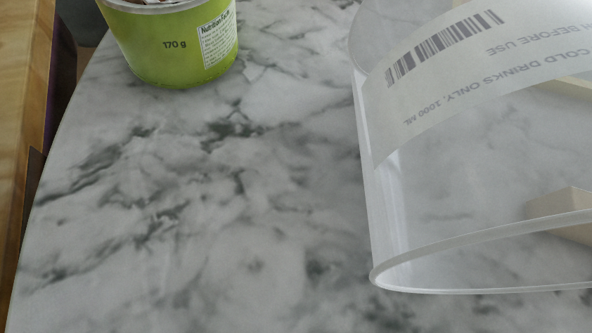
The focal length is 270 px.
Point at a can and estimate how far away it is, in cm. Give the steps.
Pixel: (194, 54)
Edges: (99, 8), (235, 4)
Size in pixels = √((235 - 99)² + (8 - 4)²) = 136 px
Real size ≈ 7.6 cm
Distance from the camera = focal length × real size / size in pixels = 270 × 7.6 / 136 = 15.1 cm
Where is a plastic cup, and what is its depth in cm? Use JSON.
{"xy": [460, 120], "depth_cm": 7.6}
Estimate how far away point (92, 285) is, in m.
0.133
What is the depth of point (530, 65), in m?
0.071
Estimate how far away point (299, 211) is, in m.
0.152
